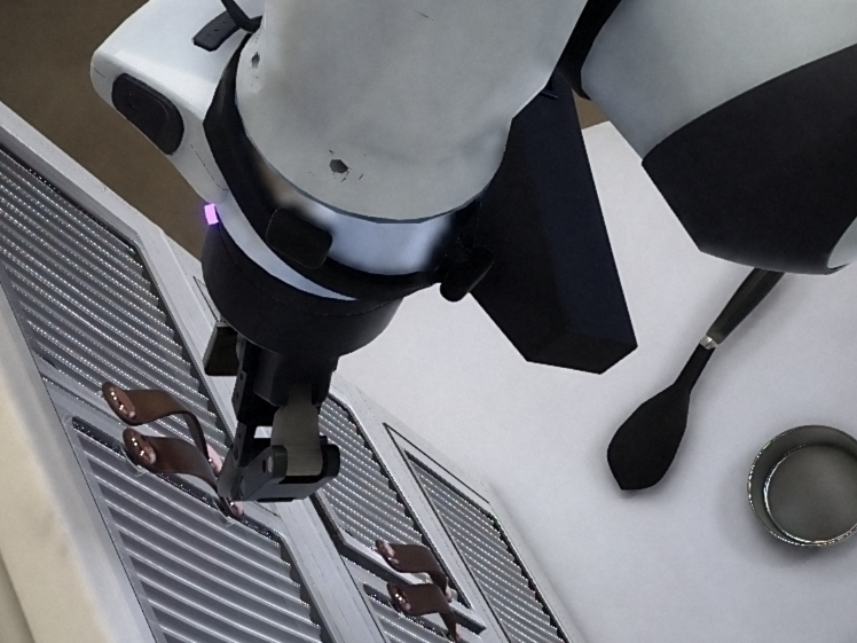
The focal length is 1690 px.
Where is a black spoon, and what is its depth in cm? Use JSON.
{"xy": [642, 469], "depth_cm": 134.4}
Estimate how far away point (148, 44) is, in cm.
54.8
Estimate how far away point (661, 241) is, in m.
1.43
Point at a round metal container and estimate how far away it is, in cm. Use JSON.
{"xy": [815, 475], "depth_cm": 129.1}
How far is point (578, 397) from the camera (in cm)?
140.8
